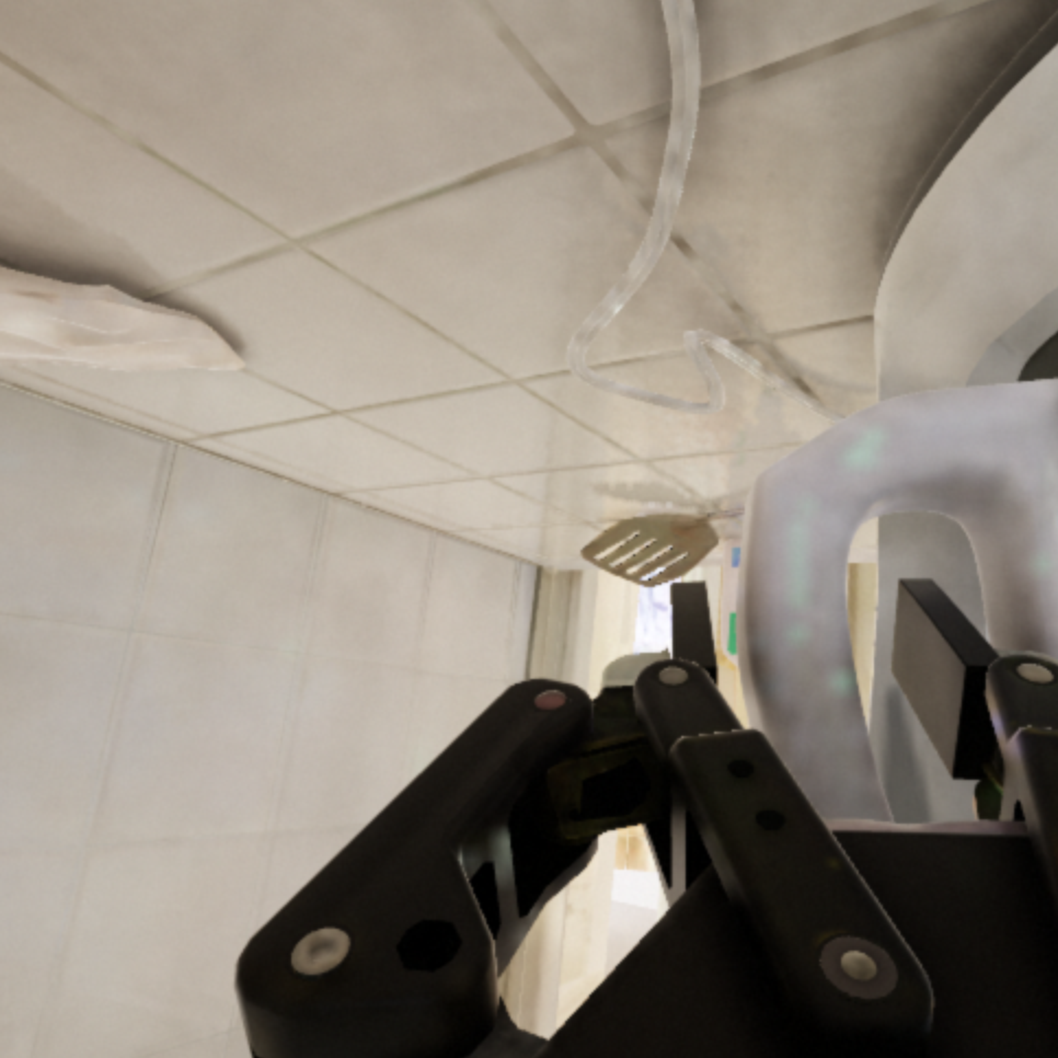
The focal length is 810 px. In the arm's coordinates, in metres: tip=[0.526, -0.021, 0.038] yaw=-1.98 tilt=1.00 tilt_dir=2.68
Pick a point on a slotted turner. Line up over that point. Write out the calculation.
Slotted turner: at (695, 529)
Going straight down, the gripper lands at: (803, 460)
Gap right in the picture ~ -0.013 m
Gap up in the picture ~ -0.364 m
Picture right, in the arm's axes = (cos(yaw), sin(yaw)) = (cos(-1.98), sin(-1.98)) = (-0.398, -0.917)
Picture up, in the arm's axes = (-sin(yaw), cos(yaw)) = (0.917, -0.398)
Move = gap right * picture right + gap up * picture up = -0.013 * (-0.398, -0.917) + (-0.364) * (0.917, -0.398) = (-0.329, 0.157) m
Target = tip + move = (0.526, -0.021) + (-0.329, 0.157) = (0.197, 0.136) m
Length of the move = sqrt((-0.329)**2 + 0.157**2) = 0.365 m
Lined up before moving (within 0.02 m)? 0.365 >= 0.02, so no
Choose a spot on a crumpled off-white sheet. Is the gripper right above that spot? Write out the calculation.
Crumpled off-white sheet: at (25, 318)
Going straight down, the gripper lands at: (803, 460)
Gap right in the picture ~ -0.253 m
Gap up in the picture ~ -0.072 m (as if seen from straight overhead; perspective puts the point's pixel above the landing spot)
Picture right, in the arm's axes = (cos(yaw), sin(yaw)) = (cos(-1.98), sin(-1.98)) = (-0.398, -0.917)
Picture up, in the arm's axes = (-sin(yaw), cos(yaw)) = (0.917, -0.398)
Move = gap right * picture right + gap up * picture up = -0.253 * (-0.398, -0.917) + (-0.072) * (0.917, -0.398) = (0.035, 0.261) m
Target = tip + move = (0.526, -0.021) + (0.035, 0.261) = (0.561, 0.240) m
Length of the move = sqrt(0.035**2 + 0.261**2) = 0.263 m
Lined up (within 0.02 m)? 0.263 >= 0.02, so no
